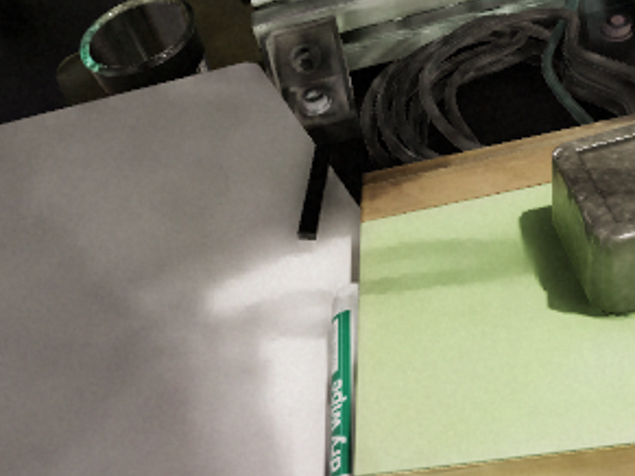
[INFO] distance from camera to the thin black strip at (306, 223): 280 mm
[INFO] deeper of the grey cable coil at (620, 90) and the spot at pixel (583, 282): the grey cable coil at (620, 90)
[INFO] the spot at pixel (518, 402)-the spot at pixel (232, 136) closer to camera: the spot at pixel (518, 402)
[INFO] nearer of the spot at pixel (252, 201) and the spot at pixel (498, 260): the spot at pixel (498, 260)
